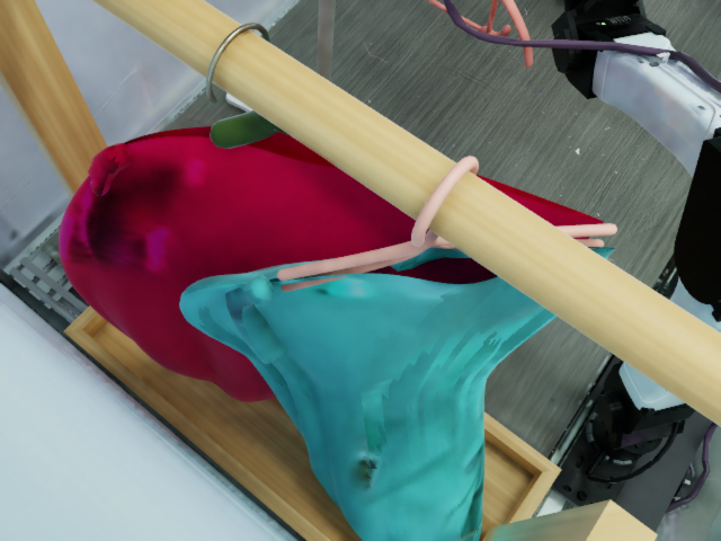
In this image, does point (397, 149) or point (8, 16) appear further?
point (8, 16)

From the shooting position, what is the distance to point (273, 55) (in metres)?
0.314

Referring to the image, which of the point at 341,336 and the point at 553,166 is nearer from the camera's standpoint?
the point at 341,336

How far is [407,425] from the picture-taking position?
2.142 feet

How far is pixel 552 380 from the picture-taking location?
2.836 feet

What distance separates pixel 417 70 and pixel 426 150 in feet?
2.632

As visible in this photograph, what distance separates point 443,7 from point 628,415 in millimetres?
455

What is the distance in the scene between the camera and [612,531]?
0.736 feet

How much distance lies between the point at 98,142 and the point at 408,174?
41.2 centimetres

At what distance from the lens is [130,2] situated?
12.99 inches

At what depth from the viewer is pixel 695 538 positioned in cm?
79.3

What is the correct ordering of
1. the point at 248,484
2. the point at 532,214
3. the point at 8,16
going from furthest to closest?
1. the point at 248,484
2. the point at 8,16
3. the point at 532,214

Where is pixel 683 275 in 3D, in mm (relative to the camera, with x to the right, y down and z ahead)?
(253, 4, 531)

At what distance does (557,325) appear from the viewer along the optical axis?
2.933 feet

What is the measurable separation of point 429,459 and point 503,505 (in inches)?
7.03

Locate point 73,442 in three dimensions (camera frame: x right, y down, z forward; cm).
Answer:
(-5.5, 3.3, 12.9)

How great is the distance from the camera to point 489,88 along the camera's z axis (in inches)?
41.08

